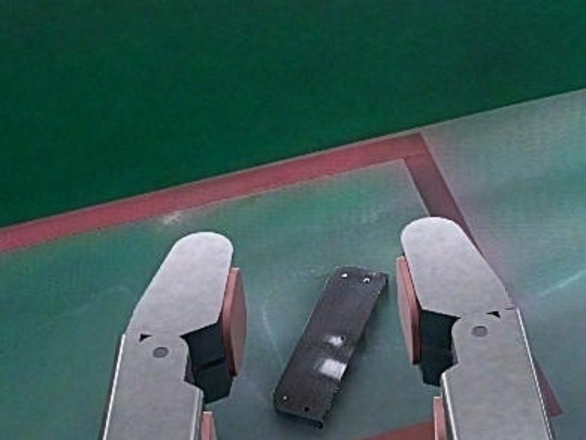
Between the spot at (404, 297) and the spot at (54, 18), the lens is nearest to the spot at (404, 297).
The spot at (54, 18) and the spot at (118, 129) are eighty-three millimetres apart.
The range from the camera to the spot at (159, 274) is five hundred thirty-three millimetres.
Checking the spot at (232, 404) against the spot at (118, 129), the one with less depth is the spot at (232, 404).
The estimated depth of the spot at (15, 151) from the camera is six hundred eighty-six millimetres.
From the viewpoint of this photo, the spot at (582, 319) is six hundred two millimetres away.
